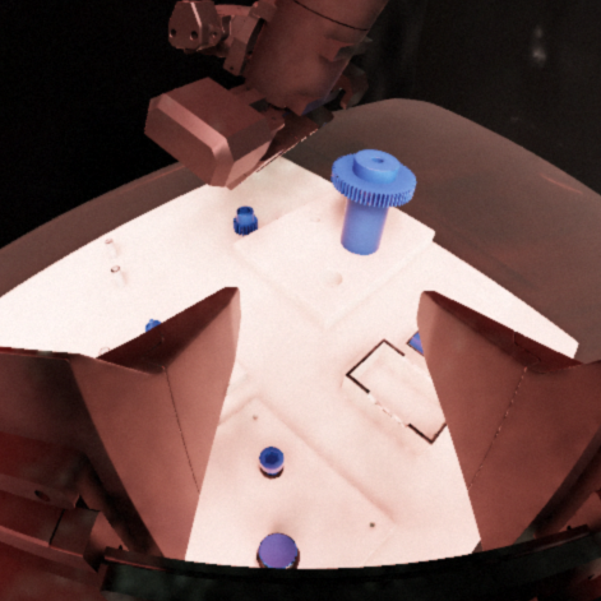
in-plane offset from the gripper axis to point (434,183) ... Right by 154 millimeters, then down by 23 millimeters.
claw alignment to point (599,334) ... Right by 276 millimeters, then down by 111 millimeters.
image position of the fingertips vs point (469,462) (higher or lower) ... Higher.
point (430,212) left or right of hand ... Right.
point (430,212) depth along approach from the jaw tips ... 293 millimeters.
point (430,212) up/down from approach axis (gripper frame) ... Down by 45 millimeters.
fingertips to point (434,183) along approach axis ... 355 millimeters.
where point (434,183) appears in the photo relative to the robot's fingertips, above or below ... Above.
